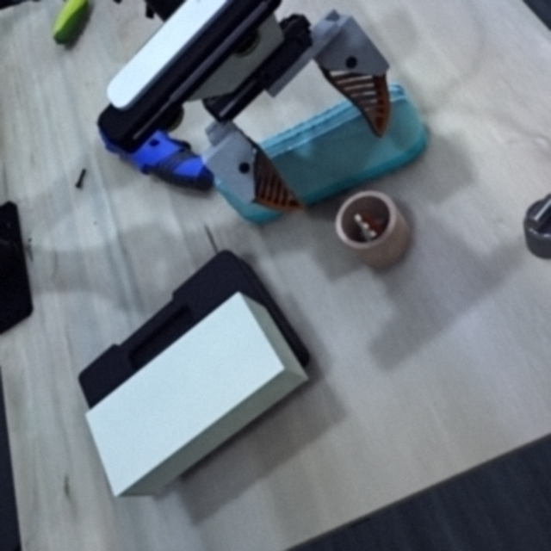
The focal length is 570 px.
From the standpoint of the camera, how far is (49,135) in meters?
0.874

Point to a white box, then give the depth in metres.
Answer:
(184, 417), 0.490 metres

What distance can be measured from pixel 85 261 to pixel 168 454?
354 millimetres

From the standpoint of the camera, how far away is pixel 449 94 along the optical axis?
0.595 meters

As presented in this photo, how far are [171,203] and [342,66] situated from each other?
0.333m

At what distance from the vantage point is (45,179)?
0.845 m

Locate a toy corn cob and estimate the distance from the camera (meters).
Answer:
(71, 27), 0.904 meters

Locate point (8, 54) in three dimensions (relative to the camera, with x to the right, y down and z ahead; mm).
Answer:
(-469, -388, 1002)

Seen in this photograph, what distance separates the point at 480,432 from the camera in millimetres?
480

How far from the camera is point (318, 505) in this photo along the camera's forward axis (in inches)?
20.42

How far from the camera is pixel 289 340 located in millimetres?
533

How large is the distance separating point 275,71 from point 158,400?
0.968 ft

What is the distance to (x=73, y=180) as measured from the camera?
81.6 cm

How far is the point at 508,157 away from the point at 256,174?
0.248m

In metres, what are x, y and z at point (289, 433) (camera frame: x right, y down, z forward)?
(0.014, 0.153, 0.553)

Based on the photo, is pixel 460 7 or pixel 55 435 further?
pixel 55 435

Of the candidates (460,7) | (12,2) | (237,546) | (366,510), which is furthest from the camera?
(460,7)

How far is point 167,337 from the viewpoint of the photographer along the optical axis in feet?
1.999

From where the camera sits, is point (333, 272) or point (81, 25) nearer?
point (333, 272)
